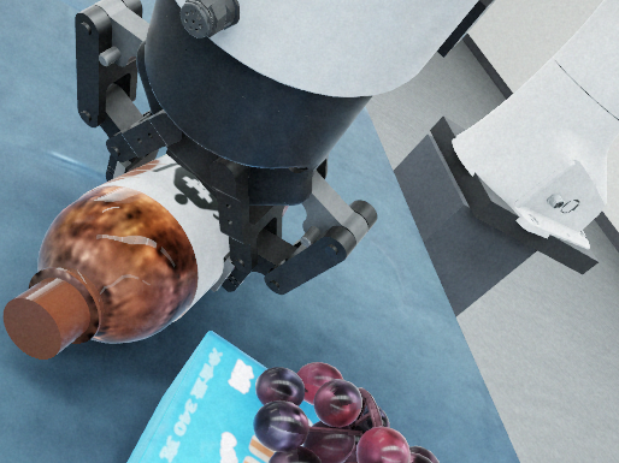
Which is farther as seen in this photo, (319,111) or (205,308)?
(205,308)

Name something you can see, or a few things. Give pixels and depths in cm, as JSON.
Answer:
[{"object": "brown container", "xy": [119, 236], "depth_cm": 23.8}]

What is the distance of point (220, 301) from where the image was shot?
1.118 ft

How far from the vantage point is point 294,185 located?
228 millimetres

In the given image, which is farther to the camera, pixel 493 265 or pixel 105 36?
pixel 493 265

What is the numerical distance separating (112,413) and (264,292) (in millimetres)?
135

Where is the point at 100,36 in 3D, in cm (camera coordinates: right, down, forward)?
(-7.8, -7.3, 23.6)

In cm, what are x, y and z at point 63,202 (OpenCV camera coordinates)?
(-12.6, -1.5, 31.8)

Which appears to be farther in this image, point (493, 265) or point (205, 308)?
point (493, 265)

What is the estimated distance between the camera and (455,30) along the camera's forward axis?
0.748 feet

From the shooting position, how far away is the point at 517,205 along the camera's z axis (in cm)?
71.5

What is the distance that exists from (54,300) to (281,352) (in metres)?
0.151

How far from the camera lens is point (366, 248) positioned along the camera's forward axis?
0.488 m

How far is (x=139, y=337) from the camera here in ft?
0.838

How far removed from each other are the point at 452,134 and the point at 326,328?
0.468m

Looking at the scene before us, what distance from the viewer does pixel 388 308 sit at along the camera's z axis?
0.446 metres

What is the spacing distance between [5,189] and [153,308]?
113 millimetres

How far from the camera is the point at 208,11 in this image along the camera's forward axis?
142 mm
